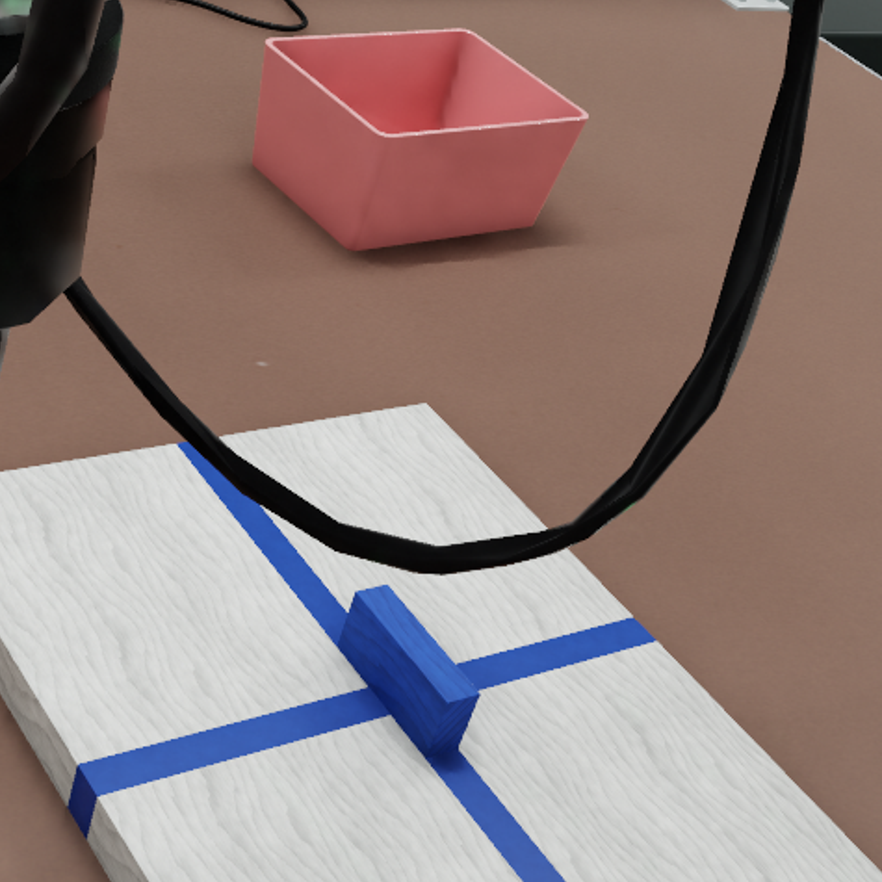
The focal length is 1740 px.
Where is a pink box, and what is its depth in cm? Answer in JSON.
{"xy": [396, 149], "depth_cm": 85.4}
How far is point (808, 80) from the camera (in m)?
0.288
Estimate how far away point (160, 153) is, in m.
0.934
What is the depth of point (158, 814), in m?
0.528
